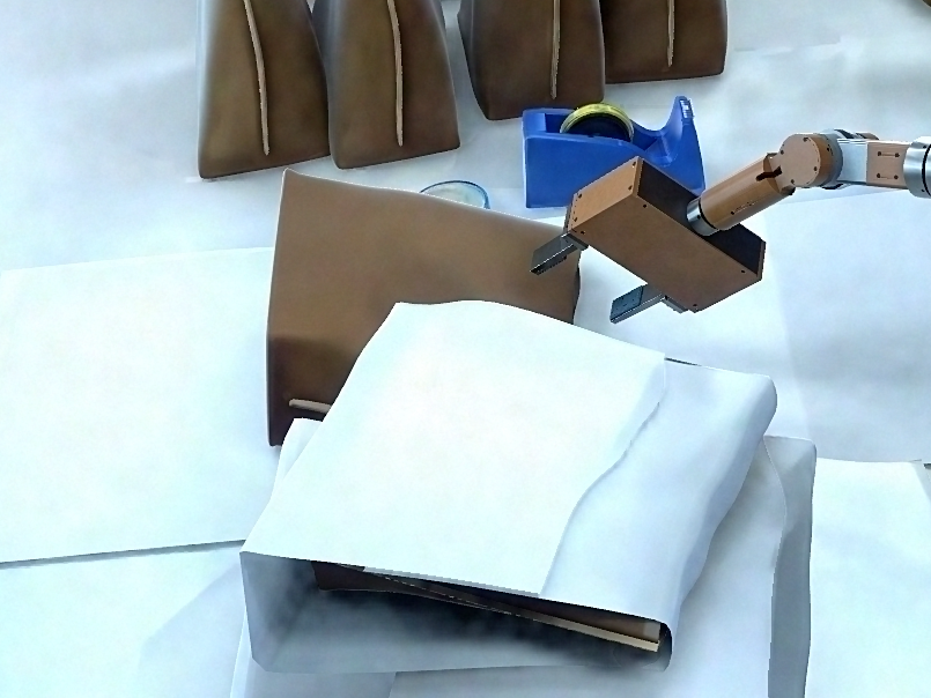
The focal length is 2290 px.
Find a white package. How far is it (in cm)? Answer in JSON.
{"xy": [480, 465], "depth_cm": 165.6}
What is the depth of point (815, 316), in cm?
226.7
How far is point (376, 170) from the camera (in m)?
2.564
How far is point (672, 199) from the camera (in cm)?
201.3
